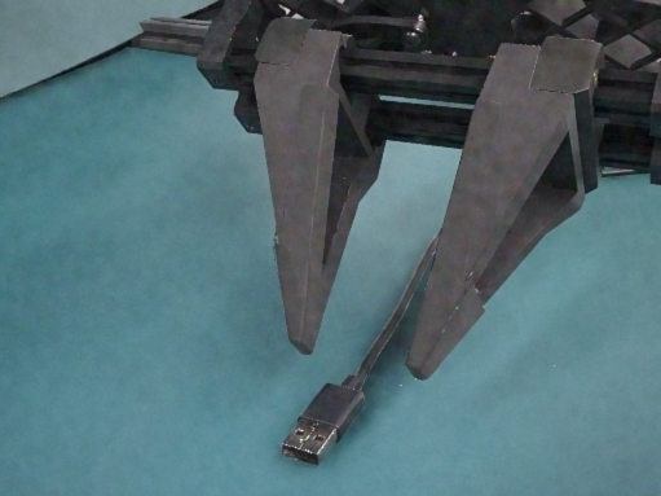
I'd like the distance from the camera to the usb plug at x=308, y=438. Report lengths in centimetres. Number only.

25.3

The black usb cable at x=366, y=365: more than 10 cm from the lens or not? Write 1 for yes and 0 for no.

1

Would you say pixel x=215, y=203 is behind pixel x=122, y=481, depth-wise, from the camera's view? Write 1 for yes and 0 for no.

1

Could you figure out which of pixel x=12, y=386 and pixel x=554, y=87 is farther away?

pixel x=12, y=386

What's the depth of pixel x=334, y=469 in this frame in centimetres? Number only.

25.0

